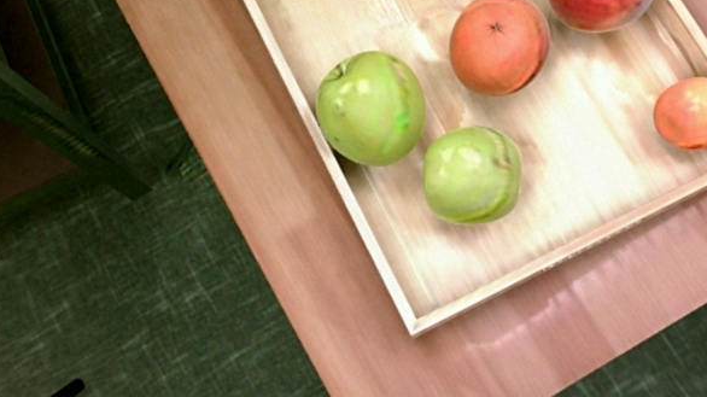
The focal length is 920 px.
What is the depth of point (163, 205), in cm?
121.4
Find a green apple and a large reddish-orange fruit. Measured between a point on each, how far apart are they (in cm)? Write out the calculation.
Green apple: at (380, 109), depth ≈ 63.0 cm
Large reddish-orange fruit: at (496, 42), depth ≈ 64.1 cm
Gap in the image plane ≈ 9.4 cm
Depth gap = 64.1 - 63.0 = 1.1 cm
Distance = sqrt(gap in the image plane^2 + depth gap^2) = sqrt(9.4^2 + 1.1^2) = 9.5 cm
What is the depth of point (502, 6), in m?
0.645
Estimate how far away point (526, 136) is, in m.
0.693
